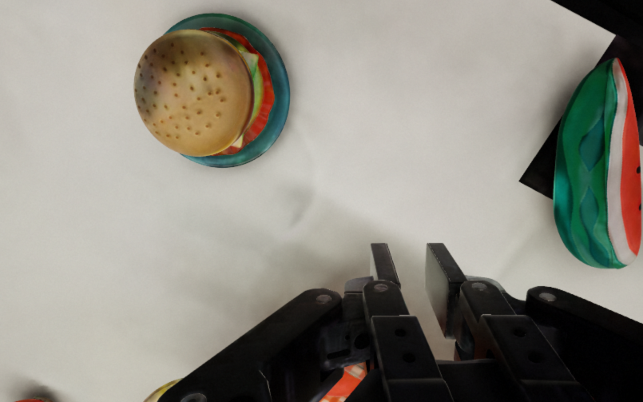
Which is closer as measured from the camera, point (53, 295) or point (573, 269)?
point (573, 269)

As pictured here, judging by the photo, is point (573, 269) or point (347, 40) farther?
point (573, 269)

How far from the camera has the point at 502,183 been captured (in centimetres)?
27.4

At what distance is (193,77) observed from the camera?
0.212m

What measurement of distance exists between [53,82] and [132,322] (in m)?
0.194

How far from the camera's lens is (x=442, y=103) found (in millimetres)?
265

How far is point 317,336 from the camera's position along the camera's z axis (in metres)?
0.108

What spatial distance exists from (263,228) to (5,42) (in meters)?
0.221

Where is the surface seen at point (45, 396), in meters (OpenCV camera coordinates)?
(-0.249, 0.177, 0.370)

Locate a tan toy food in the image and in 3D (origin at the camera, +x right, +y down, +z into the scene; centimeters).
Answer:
(183, 82), at (-7.2, -6.2, 21.3)

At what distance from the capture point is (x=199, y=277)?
12.61 inches

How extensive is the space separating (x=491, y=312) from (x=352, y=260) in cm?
19.6

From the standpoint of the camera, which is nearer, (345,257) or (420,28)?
(420,28)

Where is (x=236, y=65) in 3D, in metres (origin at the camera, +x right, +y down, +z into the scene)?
(-0.045, -0.072, 0.216)

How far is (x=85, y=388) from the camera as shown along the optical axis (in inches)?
14.26

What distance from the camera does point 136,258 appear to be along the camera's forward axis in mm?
322

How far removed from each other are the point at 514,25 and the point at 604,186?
0.112 metres

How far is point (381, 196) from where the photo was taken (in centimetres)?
28.6
